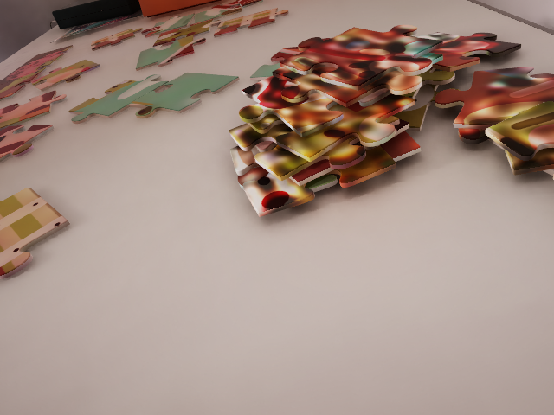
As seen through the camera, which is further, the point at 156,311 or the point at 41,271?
the point at 41,271

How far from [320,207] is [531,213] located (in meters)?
0.058

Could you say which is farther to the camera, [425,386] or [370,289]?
[370,289]

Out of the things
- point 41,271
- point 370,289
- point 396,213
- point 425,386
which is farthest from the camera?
point 41,271

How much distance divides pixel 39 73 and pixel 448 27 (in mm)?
363

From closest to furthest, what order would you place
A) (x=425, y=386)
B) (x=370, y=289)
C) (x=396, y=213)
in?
(x=425, y=386) → (x=370, y=289) → (x=396, y=213)

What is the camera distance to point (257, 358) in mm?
100

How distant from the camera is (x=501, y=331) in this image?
0.091 meters

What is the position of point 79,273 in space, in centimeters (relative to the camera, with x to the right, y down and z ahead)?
(-6.4, 2.1, 14.4)

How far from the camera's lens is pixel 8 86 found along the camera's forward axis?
15.71 inches

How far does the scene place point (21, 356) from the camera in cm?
11.9

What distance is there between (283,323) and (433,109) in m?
0.112

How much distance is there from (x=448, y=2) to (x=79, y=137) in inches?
9.57

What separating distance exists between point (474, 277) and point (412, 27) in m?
0.131

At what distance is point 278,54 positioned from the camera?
275mm

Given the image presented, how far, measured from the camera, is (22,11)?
70.3cm

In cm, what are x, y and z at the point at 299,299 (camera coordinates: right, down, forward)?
(0.6, 2.3, 11.1)

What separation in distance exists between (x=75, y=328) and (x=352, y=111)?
0.113m

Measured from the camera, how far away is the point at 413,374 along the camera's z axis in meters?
0.088

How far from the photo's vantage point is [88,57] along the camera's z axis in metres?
0.431

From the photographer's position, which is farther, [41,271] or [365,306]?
[41,271]

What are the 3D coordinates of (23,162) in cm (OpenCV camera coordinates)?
(-13.7, -2.4, 23.9)

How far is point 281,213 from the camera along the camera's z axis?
0.468 feet
